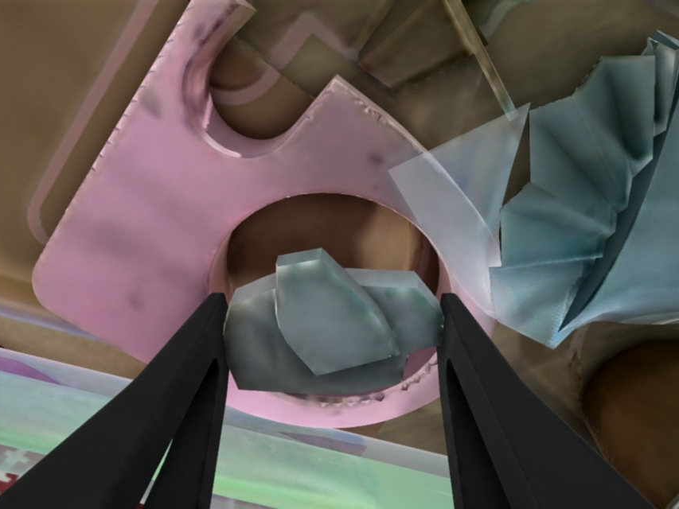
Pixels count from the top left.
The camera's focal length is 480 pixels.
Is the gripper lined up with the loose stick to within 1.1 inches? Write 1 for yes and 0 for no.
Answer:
0
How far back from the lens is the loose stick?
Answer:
~4.4 inches.
